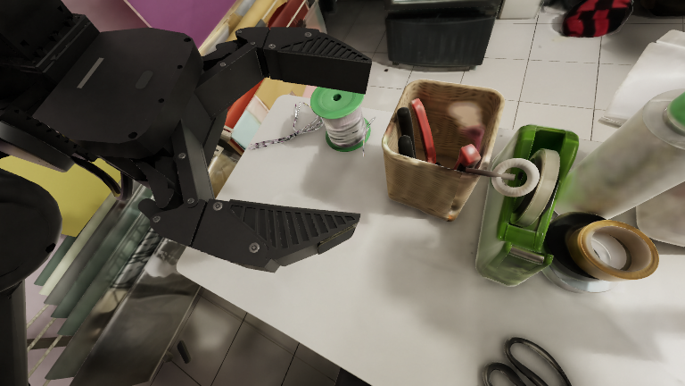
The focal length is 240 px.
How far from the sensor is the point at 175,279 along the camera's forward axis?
0.902 meters

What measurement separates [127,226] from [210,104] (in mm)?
988

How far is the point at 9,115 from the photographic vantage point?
14.2 cm

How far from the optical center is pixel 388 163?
1.001 feet

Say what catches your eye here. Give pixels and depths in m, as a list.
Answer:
- gold roll (642, 255): 0.261 m

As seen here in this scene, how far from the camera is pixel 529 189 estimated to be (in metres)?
0.219

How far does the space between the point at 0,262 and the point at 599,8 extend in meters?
2.057

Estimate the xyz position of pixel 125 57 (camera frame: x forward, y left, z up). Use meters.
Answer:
(0.129, 0.118, 0.073)

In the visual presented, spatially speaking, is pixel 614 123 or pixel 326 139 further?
pixel 326 139

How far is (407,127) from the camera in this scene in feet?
1.033

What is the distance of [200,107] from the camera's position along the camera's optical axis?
15.0cm

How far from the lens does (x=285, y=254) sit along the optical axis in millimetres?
107

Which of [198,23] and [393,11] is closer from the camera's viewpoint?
[198,23]

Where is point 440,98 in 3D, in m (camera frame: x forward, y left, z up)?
(0.330, -0.135, 0.130)

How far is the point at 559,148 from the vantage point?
1.005 feet

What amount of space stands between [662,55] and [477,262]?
30.8cm

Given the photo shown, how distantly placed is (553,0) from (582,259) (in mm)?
1851

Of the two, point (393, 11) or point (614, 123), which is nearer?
point (614, 123)
